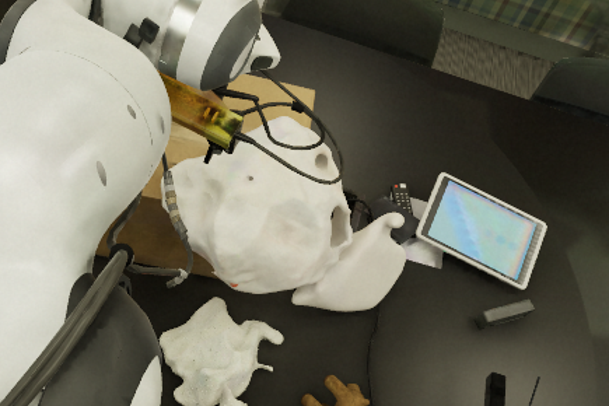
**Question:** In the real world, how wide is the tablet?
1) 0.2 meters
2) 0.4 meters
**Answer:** 1) 0.2 meters

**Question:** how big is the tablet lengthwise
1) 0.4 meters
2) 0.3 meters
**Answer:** 2) 0.3 meters

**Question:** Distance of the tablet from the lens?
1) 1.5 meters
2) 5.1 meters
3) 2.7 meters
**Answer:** 1) 1.5 meters

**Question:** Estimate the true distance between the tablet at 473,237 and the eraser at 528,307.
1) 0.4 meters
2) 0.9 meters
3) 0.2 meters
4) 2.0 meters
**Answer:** 3) 0.2 meters

